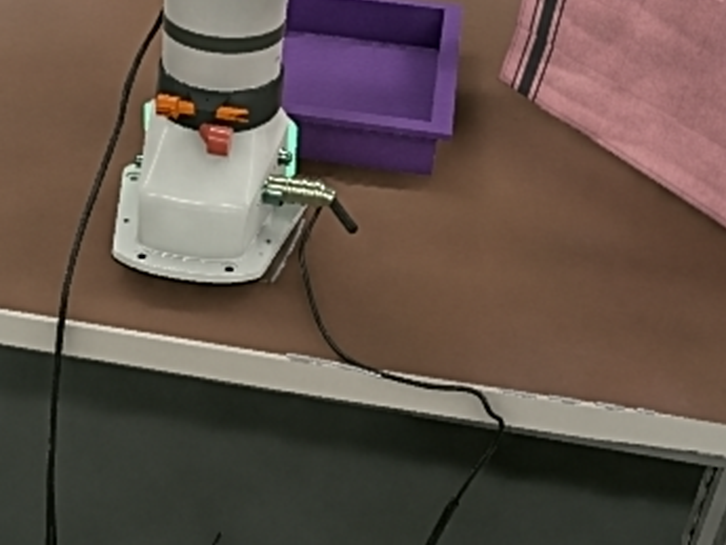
Which one is farther, camera-wise: the surface at x=586, y=123 or the surface at x=47, y=402?
Answer:
surface at x=47, y=402
I need to know which of the surface at x=34, y=135 and the surface at x=9, y=369 is farther from the camera.
Answer:
surface at x=9, y=369
Of the two, the surface at x=459, y=274 and the surface at x=226, y=539, which is closest to the camera?
Answer:
surface at x=459, y=274
How far back from the lens is the surface at x=150, y=127? Give it in metres. Leave out the unit.
Answer:
1.08
distance from the surface at x=34, y=135 to the surface at x=150, y=127? Give it in metres. Leave out the unit.
Answer:
0.25
